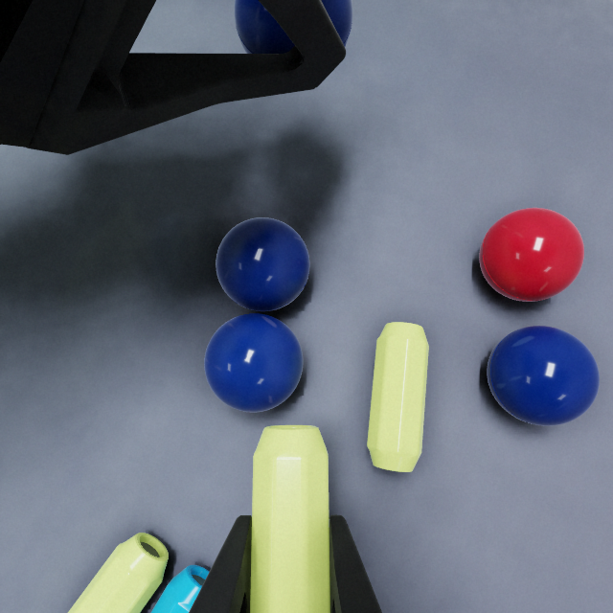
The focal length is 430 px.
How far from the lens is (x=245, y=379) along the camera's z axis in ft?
0.444

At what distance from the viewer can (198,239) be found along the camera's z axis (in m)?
0.180

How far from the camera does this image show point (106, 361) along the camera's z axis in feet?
0.557

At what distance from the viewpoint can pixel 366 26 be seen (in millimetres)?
202

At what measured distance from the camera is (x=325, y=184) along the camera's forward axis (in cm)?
18.5

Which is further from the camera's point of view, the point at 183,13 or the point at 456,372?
the point at 183,13

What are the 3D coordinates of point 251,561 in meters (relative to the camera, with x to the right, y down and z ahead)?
(-0.013, 0.059, 0.100)

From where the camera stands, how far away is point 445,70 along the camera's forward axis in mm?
197

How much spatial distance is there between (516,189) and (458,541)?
0.468 ft

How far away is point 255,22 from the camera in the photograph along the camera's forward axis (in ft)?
0.380

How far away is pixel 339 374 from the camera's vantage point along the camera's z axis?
0.168m

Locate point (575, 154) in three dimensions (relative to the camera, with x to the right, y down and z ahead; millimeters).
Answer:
(117, -66, 188)

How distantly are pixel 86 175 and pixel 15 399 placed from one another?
96 millimetres

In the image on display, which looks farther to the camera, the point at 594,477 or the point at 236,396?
the point at 594,477

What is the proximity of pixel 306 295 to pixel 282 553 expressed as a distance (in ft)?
0.326

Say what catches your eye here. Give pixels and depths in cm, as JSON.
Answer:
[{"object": "dark blue ball", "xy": [548, 360], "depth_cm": 13.6}, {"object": "red ball", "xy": [531, 256], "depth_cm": 14.5}, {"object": "yellow stick", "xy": [286, 498], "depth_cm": 9.7}]

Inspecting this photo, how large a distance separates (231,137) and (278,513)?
15.5cm

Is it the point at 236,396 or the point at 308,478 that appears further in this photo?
the point at 236,396
